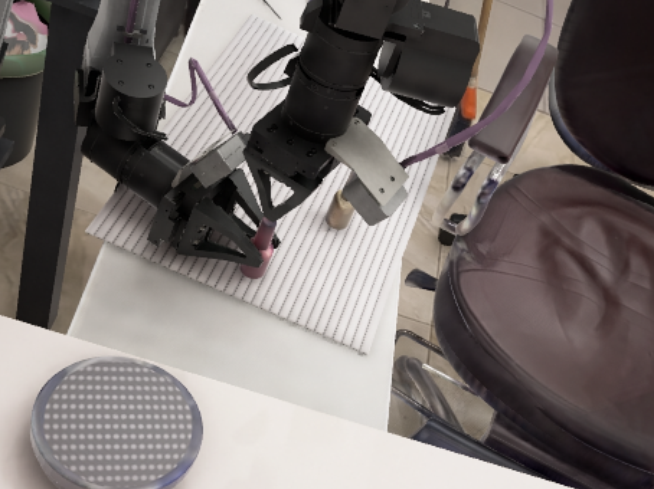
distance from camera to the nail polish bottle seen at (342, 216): 100 cm
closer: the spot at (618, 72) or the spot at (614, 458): the spot at (614, 458)
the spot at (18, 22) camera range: 183 cm
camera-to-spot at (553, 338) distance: 117 cm
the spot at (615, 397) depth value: 113 cm
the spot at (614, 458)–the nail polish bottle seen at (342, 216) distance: 43 cm
